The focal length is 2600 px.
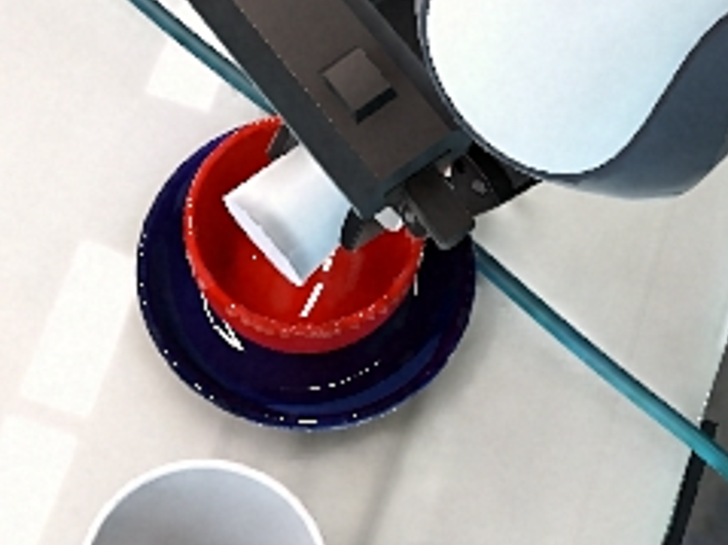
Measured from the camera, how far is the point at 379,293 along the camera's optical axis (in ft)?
3.40

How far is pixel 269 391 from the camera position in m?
1.04

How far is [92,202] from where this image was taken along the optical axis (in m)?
1.08

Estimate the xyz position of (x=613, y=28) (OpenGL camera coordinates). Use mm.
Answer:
(59, 58, -630)

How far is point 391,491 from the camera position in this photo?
1.04 m

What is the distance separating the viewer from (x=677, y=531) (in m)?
1.39

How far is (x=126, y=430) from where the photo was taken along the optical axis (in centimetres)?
104.1

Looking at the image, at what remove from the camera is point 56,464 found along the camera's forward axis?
103.5cm

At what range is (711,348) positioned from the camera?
3.488 ft

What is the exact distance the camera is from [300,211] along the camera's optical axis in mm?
945
